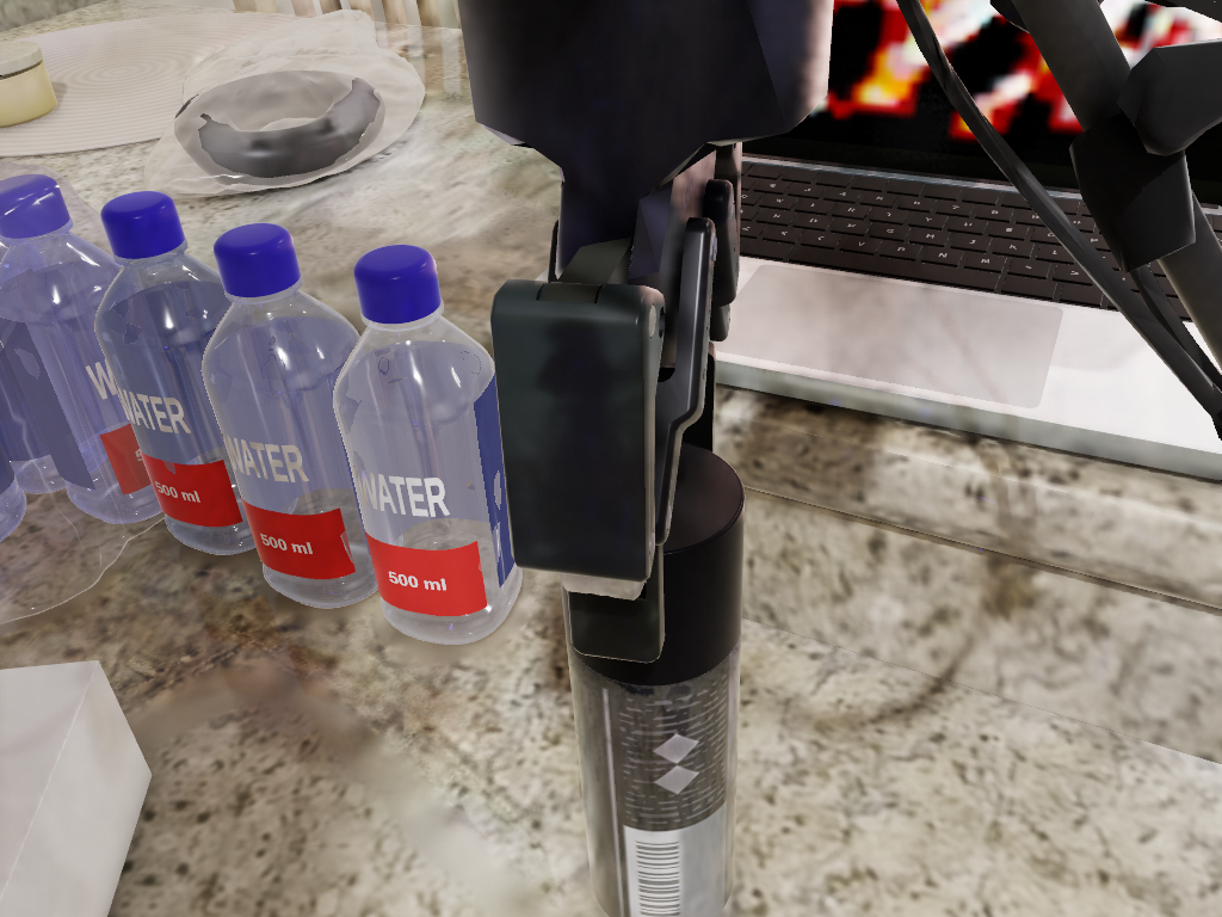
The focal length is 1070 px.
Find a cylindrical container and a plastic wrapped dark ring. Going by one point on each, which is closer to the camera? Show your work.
Cylindrical container: at (642, 756), depth ≈ 31.0 cm
Plastic wrapped dark ring: at (250, 125), depth ≈ 63.2 cm
Depths: 31.0 < 63.2
Closer to the camera: cylindrical container
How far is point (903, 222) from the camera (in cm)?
52.1
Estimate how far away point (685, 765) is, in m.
0.31
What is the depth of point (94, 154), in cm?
69.9
